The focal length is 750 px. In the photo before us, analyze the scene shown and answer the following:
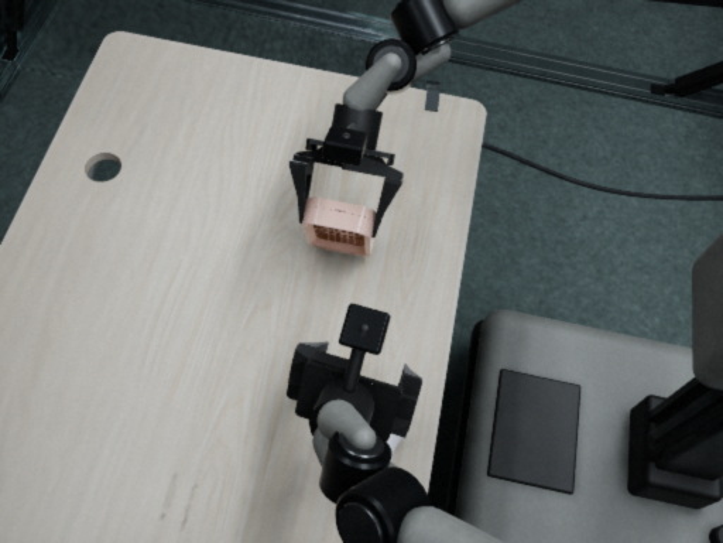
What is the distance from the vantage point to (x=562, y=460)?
1.296 meters

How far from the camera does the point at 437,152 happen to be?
1.085 m

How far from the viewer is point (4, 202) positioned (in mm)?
1718

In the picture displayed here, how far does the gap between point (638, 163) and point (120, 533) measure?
5.044 ft

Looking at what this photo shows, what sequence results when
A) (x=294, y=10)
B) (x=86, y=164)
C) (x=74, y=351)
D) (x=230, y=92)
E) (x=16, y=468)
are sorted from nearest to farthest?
1. (x=16, y=468)
2. (x=74, y=351)
3. (x=86, y=164)
4. (x=230, y=92)
5. (x=294, y=10)

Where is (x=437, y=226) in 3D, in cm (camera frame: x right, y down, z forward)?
(10.4, -6.1, 102.5)

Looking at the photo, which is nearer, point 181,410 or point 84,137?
point 181,410

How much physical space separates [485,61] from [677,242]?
2.223ft

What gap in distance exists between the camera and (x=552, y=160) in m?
1.867

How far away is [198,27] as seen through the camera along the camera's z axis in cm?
200.7

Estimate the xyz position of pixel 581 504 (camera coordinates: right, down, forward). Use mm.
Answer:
(373, 395, 1269)

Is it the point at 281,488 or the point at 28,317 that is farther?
the point at 28,317

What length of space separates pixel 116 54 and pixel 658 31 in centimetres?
158.4

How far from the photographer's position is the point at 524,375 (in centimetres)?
136.5

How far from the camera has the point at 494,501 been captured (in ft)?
4.146

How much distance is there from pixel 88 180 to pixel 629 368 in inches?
39.14

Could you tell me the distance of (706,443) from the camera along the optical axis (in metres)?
1.074
